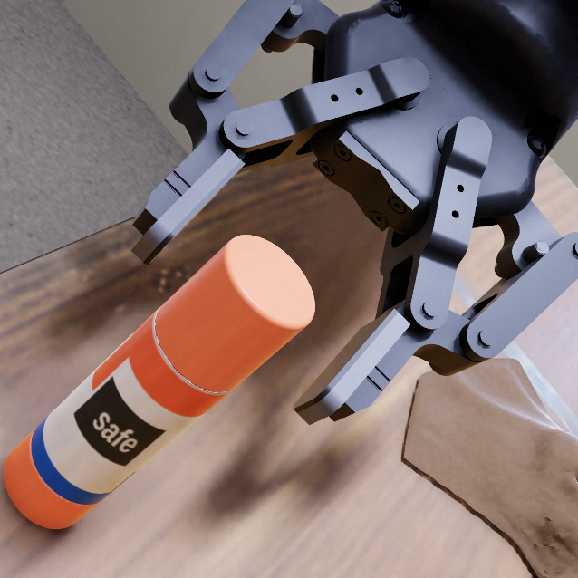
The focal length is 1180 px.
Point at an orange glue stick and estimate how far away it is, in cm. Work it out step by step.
Position in the image: (86, 435)
Edge pixels: (75, 389), (141, 467)
Size in the image = √((141 − 75)² + (467 − 389)²) = 102 px
Real size ≈ 2.7 cm
Depth = focal length × real size / size in the image = 1180 × 2.7 / 102 = 31.2 cm
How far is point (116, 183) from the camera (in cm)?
200.0
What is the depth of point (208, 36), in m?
2.097
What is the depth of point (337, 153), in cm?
36.5
